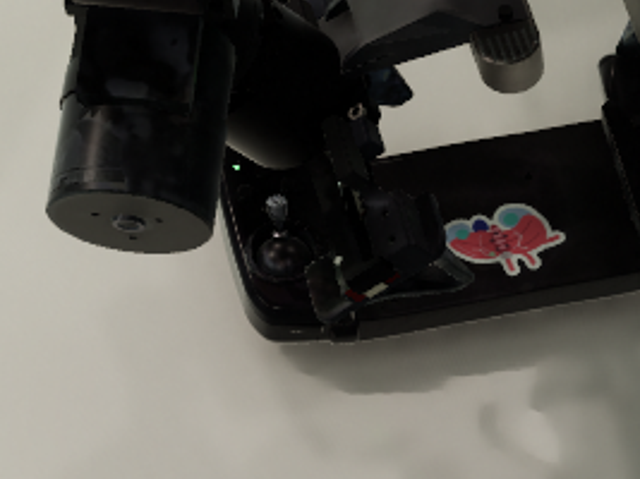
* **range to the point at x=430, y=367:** 4.3 ft
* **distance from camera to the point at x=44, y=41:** 4.7 ft
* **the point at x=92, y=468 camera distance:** 4.2 ft
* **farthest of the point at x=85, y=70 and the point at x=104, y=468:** the point at x=104, y=468
